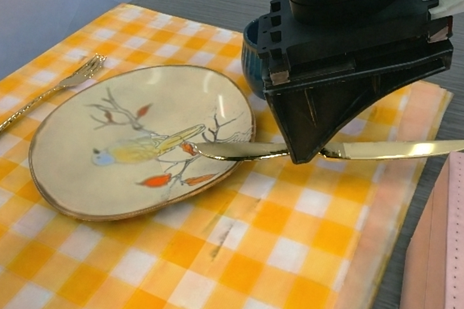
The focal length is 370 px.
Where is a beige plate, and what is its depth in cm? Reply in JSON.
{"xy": [155, 128], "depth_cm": 36.2}
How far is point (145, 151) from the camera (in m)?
0.34
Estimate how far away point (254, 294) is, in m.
0.26
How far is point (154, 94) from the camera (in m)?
0.39
